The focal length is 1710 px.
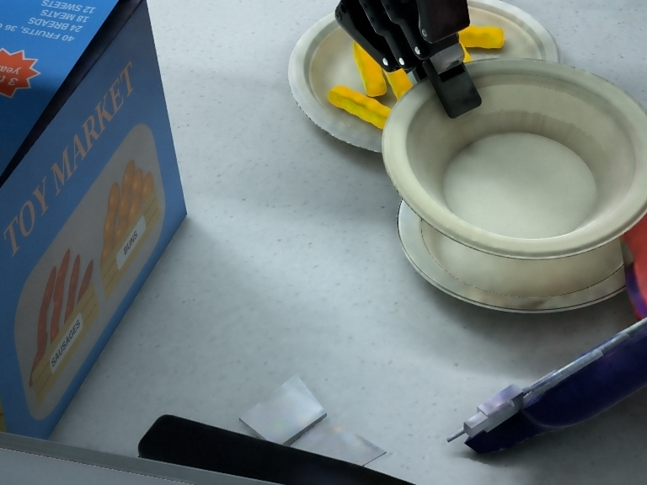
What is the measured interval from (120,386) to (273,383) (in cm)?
8.5

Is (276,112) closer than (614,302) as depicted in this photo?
No

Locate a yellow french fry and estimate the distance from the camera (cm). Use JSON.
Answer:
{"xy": [341, 100], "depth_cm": 110.4}

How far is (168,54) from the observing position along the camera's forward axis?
1176mm

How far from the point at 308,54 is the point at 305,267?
187mm

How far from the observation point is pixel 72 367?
36.86 inches

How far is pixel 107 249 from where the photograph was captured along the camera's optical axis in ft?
3.12

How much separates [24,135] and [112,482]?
0.18m

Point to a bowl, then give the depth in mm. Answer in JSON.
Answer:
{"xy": [540, 173], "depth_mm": 996}

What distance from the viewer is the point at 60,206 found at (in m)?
0.89

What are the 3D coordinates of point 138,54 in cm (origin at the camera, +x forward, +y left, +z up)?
(94.5, 10.2, 10.4)

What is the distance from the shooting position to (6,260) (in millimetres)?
846

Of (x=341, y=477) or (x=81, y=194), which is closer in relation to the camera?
(x=341, y=477)

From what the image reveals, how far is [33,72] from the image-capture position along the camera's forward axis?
0.88 metres

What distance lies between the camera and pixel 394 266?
1002mm

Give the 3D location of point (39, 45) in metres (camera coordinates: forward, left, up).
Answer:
(0.892, 0.148, 0.102)

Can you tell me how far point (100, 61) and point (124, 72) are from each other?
31mm

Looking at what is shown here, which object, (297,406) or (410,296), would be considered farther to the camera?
(410,296)

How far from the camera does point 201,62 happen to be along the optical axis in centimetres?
116.6
